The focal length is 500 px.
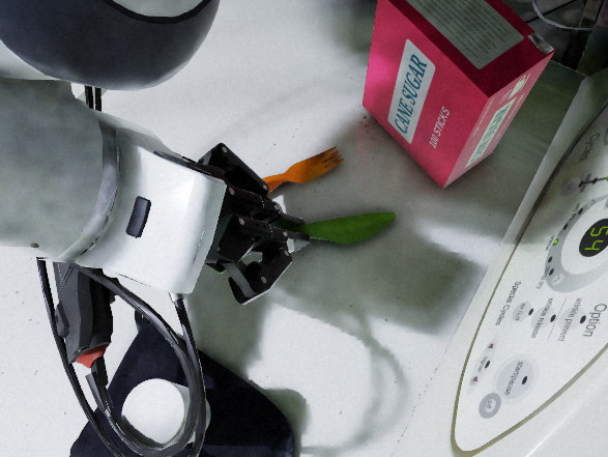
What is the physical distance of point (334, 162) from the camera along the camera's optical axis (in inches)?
19.72

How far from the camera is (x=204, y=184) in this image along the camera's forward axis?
24.5 cm

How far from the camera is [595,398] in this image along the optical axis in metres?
0.285

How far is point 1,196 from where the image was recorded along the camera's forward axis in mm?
215

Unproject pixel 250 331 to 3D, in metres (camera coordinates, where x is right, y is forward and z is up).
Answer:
(-0.047, 0.437, -0.089)

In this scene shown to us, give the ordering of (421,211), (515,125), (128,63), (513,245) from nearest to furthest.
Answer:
(128,63) < (513,245) < (421,211) < (515,125)

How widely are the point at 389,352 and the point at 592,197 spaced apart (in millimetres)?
203

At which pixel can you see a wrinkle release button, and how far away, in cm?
[543, 318], 35.2 cm

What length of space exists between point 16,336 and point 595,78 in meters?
0.600

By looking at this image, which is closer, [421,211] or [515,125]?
[421,211]

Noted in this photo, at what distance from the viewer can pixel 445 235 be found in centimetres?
46.9

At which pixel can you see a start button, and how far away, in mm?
(521, 376), 334 mm

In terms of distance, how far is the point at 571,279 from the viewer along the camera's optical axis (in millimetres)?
356

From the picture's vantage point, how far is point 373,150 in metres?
0.505

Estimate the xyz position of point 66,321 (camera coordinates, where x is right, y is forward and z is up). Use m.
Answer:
(-0.155, 0.326, -0.061)

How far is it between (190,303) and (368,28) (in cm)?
35.5

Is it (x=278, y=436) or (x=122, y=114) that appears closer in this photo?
(x=278, y=436)

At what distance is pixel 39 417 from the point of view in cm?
41.1

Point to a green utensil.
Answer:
[341,230]

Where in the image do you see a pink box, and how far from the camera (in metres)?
(458, 101), 0.383 metres

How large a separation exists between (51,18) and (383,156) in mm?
384

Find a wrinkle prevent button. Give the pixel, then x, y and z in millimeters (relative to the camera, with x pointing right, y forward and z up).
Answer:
(575, 315), at (178, 331, -57)
